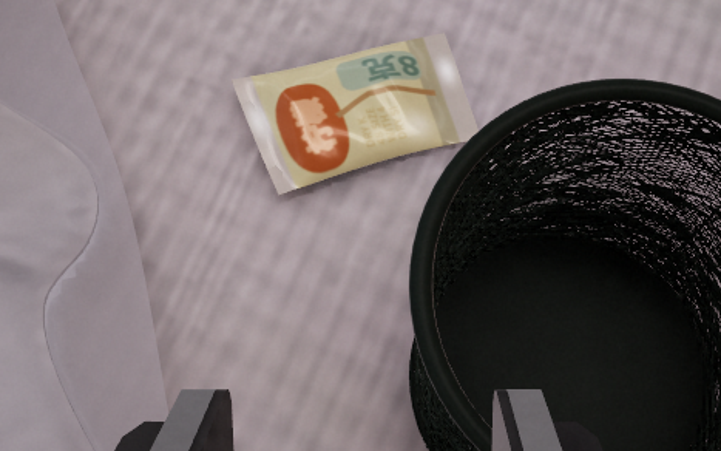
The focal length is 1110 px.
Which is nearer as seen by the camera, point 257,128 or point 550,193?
point 550,193

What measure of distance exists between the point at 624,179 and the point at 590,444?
131 millimetres

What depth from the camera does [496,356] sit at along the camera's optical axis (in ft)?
1.005

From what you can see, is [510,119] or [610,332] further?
[610,332]

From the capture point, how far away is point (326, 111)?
324 mm

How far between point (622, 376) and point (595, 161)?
71 millimetres

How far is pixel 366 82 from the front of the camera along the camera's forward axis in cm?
32.8

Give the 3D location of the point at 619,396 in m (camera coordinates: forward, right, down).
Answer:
(0.302, 0.071, 0.047)

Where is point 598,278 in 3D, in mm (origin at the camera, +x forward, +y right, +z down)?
(313, 67, 15)

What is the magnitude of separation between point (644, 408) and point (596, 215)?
5.4 centimetres

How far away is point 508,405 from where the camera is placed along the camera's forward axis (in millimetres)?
157

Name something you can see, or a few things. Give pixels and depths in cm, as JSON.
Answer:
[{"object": "yellow candy packet", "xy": [346, 102], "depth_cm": 32.6}, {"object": "black mesh pen holder", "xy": [581, 346], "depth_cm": 30.7}]

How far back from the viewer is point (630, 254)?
314mm

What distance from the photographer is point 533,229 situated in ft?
1.016

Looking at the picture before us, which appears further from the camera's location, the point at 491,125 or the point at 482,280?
the point at 482,280

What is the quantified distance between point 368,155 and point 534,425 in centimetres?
18.1

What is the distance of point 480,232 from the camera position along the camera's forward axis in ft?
0.954

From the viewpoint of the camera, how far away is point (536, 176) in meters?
0.268
